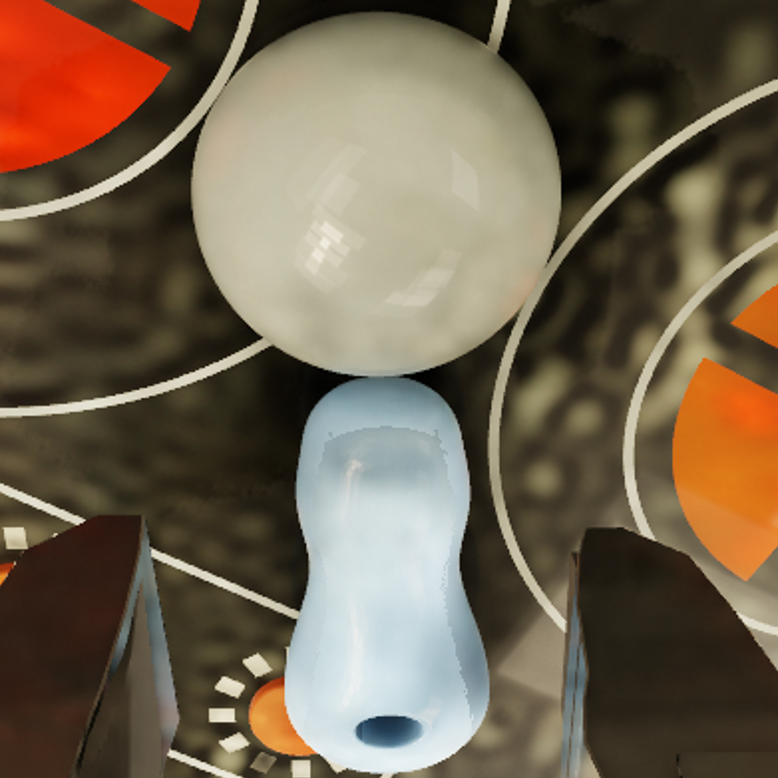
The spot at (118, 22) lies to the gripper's left.
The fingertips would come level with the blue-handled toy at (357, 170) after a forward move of 1.2cm.
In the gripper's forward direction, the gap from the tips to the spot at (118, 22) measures 2.7cm.
